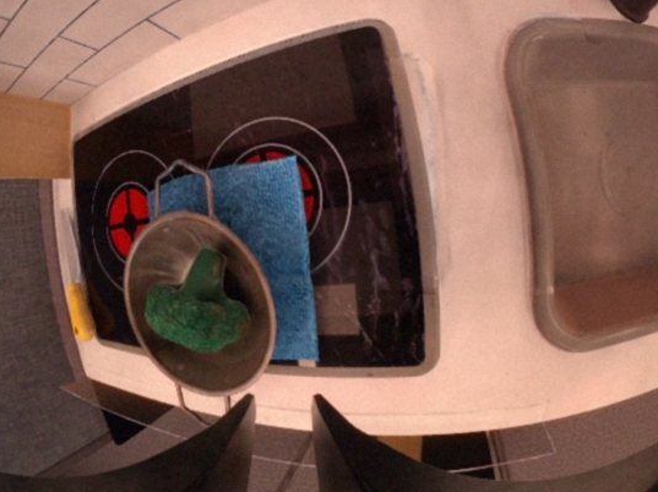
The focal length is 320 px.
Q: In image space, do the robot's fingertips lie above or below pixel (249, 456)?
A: In the picture, the robot's fingertips are above pixel (249, 456).
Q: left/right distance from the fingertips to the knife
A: Around 0.174 m left.
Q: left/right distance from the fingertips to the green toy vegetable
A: Around 0.045 m left.
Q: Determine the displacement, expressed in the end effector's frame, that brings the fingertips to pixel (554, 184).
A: Move 0.187 m right, 0.057 m up and 0.097 m forward.
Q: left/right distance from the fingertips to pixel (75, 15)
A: Around 0.126 m left.
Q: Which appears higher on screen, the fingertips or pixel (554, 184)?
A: In the image, pixel (554, 184) appears higher than the fingertips.
